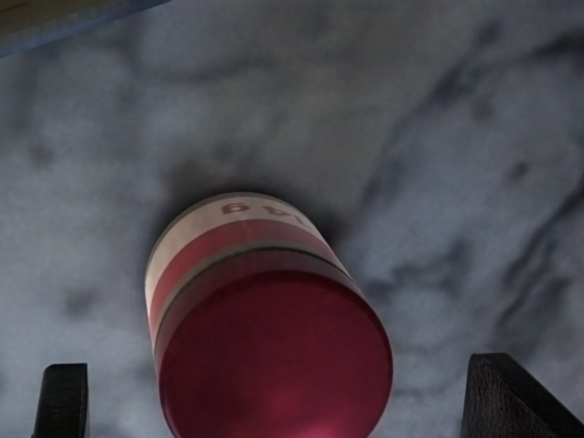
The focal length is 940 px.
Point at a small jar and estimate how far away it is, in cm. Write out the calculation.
Position in the image: (299, 392)
Edge pixels: (152, 349), (380, 319)
Apparent span = √((380 - 152)² + (349 - 319)²) = 230 px
Real span ≈ 4.2 cm
Depth = focal length · real span / apparent span = 940 · 4.2 / 230 = 17.2 cm
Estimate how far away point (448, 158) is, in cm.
21.9
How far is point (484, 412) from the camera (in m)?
0.157
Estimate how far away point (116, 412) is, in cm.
23.1
